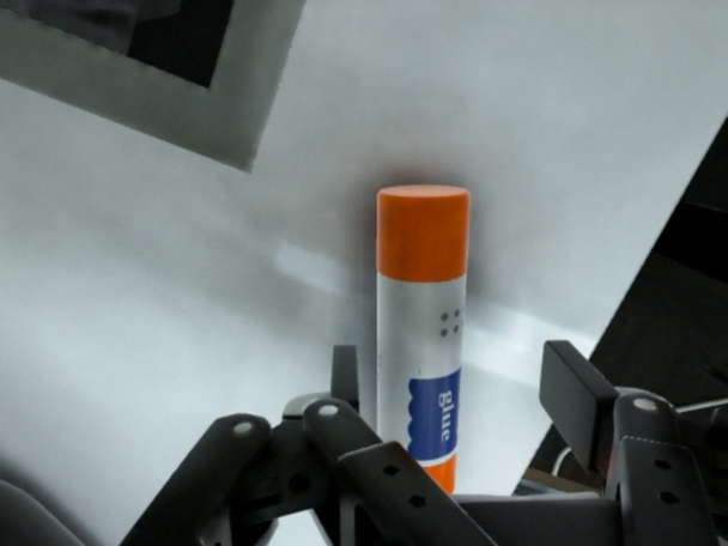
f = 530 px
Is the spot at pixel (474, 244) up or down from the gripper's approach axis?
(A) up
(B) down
(A)
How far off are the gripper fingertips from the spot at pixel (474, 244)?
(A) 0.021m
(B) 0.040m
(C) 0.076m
(B)
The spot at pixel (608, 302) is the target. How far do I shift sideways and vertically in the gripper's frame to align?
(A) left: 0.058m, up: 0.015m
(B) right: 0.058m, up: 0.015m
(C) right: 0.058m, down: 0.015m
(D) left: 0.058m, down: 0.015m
(B)
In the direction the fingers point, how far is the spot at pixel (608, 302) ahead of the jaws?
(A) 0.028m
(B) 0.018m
(B)
